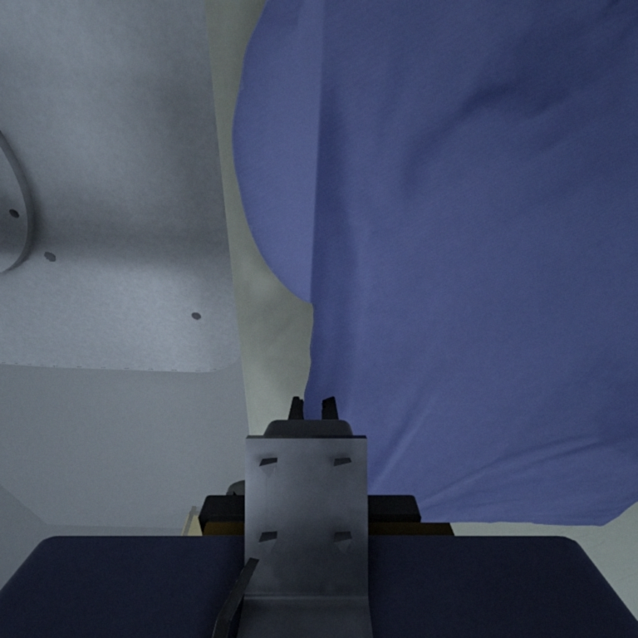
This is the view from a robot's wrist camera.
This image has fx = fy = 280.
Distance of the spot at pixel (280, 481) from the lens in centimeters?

6.2

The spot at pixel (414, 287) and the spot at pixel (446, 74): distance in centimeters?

8.0

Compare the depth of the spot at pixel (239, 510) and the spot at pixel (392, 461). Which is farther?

spot at pixel (392, 461)

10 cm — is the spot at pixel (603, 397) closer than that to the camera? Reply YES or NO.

NO.

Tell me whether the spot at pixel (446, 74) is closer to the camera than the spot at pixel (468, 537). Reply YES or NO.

NO.

